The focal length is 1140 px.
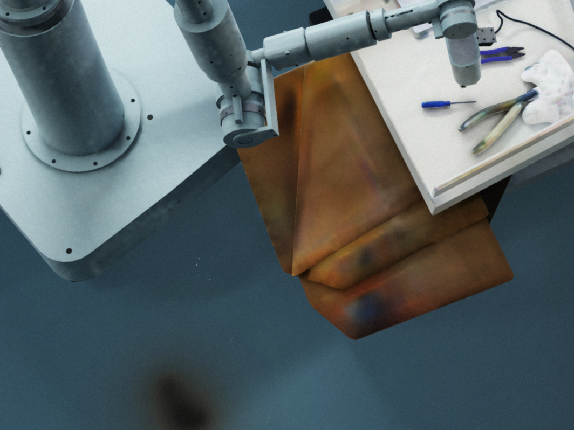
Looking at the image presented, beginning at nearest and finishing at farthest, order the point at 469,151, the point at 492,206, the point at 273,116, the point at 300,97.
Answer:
the point at 273,116, the point at 469,151, the point at 300,97, the point at 492,206

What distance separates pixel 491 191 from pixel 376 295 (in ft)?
1.154

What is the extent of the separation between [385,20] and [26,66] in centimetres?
68.0

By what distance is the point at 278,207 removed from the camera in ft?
6.630

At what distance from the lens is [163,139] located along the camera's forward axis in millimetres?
2386

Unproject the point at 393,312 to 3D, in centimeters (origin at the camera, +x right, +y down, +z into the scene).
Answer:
(18.5, 16.9, 197.6)

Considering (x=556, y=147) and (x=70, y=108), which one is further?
(x=70, y=108)

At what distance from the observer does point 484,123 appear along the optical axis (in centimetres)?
197.1

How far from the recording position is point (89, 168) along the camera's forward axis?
7.729 ft

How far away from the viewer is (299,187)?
2.026 m

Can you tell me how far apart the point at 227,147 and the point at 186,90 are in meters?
0.155

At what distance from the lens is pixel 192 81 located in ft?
7.978

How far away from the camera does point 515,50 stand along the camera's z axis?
6.599ft

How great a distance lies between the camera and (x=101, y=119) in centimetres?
227.1

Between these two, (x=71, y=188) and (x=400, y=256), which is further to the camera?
(x=71, y=188)

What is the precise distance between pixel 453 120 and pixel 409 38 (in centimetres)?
17.6

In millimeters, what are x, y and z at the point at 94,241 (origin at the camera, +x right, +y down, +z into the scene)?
(-391, 54, 2312)

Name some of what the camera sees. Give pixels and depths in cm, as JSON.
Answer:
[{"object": "crumpled white cloth", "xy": [545, 69], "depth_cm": 198.6}, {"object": "brown bag", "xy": [474, 266], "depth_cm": 200.0}, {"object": "pliers", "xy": [524, 98], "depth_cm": 196.9}]
